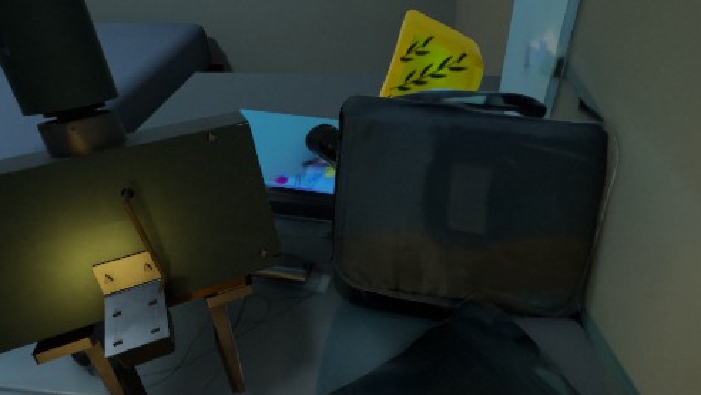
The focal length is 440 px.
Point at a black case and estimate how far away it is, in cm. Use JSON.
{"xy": [510, 227], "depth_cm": 41.9}
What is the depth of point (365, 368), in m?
0.406
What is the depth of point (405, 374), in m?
0.350
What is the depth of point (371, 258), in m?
0.445
